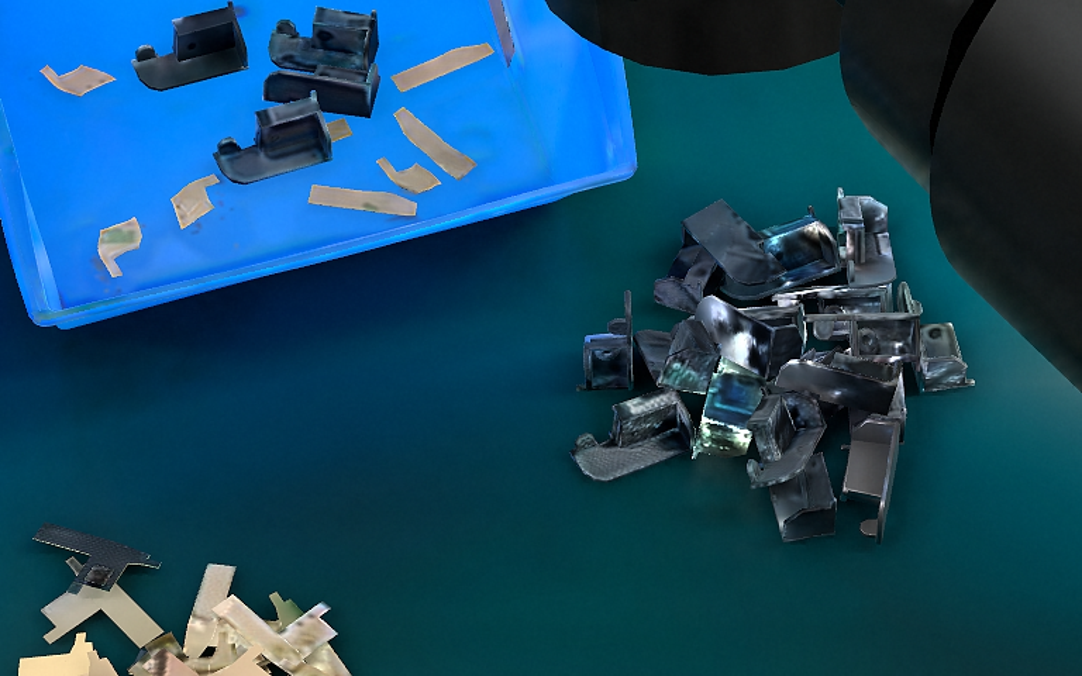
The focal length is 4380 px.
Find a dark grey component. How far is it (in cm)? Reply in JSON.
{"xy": [296, 127], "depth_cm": 88.0}
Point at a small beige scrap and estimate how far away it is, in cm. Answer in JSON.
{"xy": [417, 178], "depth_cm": 88.0}
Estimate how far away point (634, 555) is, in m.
0.832
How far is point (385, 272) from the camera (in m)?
0.875
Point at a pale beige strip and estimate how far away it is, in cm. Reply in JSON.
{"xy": [238, 614], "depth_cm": 81.7}
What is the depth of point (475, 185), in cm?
88.1
